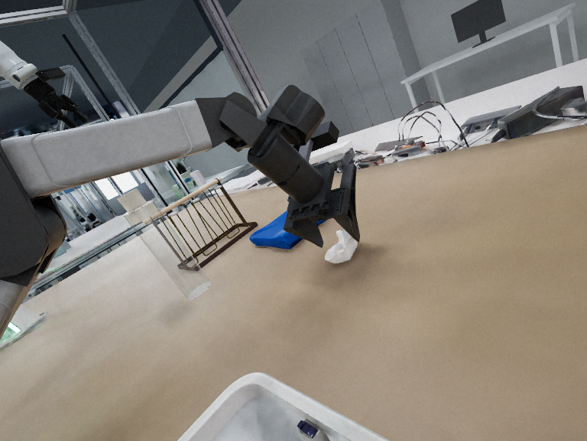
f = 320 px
Operator: Check whether the clear bottle located at (196, 280) lies at a greater depth than the spot at pixel (430, 333).
Robot: yep
Operator: Tell me the distance from the camera to the wire cup rack located at (251, 224). In inches, please.
Robot: 41
Operator: distance camera the white crumpled tissue located at (348, 241)
In inches, please.
Robot: 21
Operator: Which of the two, the white box located at (340, 151) or the adapter located at (580, 105), is further from the camera?
Robot: white box
Operator: What's the as-the-crow-flies distance from the adapter located at (580, 105) to the white crumpled tissue located at (348, 241)? In inches, please.
Robot: 23
Operator: How far is the spot at pixel (556, 347) from the white box located at (340, 151)? In inches, please.
Robot: 42
Operator: The spot at pixel (374, 191) is how far from the camera? In inches, please.
Robot: 31
